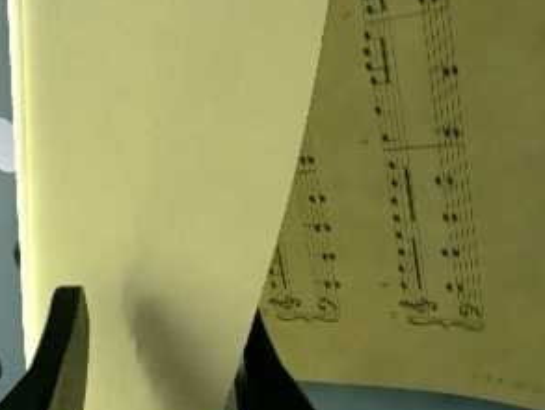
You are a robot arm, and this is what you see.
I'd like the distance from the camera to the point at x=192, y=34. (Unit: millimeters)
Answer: 119 millimeters.
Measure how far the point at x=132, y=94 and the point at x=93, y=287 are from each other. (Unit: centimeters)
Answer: 5.2 centimeters.
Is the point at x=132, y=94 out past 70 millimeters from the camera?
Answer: Yes.
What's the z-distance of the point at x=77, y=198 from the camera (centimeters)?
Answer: 17.2 centimeters.
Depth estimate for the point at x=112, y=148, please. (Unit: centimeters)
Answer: 15.3 centimeters.
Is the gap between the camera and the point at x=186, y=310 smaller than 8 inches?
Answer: Yes.
